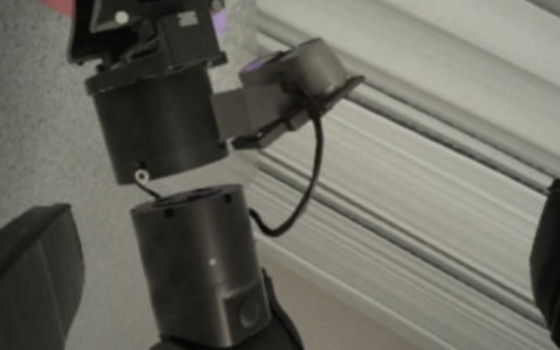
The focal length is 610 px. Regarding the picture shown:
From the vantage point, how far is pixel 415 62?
84.2cm

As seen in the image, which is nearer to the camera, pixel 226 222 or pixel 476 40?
pixel 226 222

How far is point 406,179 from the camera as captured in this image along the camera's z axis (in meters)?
1.15

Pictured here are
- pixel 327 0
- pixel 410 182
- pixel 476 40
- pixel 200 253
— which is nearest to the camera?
pixel 200 253

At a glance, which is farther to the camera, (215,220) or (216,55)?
(215,220)

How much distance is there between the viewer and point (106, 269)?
88.9 centimetres

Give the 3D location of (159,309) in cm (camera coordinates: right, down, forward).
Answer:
(-5.7, 6.3, 28.8)

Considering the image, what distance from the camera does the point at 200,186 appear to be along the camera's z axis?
112.0cm

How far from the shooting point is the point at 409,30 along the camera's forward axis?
81.9 cm

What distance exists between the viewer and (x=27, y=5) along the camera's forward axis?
1.463 feet

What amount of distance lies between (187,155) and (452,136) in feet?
2.46

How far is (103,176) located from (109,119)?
464mm

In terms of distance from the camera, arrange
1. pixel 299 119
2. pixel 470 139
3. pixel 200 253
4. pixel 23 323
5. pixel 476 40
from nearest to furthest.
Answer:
pixel 23 323
pixel 200 253
pixel 299 119
pixel 476 40
pixel 470 139

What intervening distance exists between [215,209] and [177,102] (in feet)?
0.17

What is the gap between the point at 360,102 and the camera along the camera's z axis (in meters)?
1.03

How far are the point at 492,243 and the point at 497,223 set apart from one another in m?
0.09

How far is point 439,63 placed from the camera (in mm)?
821

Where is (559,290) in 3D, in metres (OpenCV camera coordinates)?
(0.053, 0.022, 0.117)

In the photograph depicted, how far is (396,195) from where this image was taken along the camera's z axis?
1232 mm

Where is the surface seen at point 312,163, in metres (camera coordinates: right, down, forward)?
(0.071, -0.025, 1.338)

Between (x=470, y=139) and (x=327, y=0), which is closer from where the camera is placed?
(x=327, y=0)

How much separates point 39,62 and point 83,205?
0.25 m

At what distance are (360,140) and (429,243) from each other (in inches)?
15.66
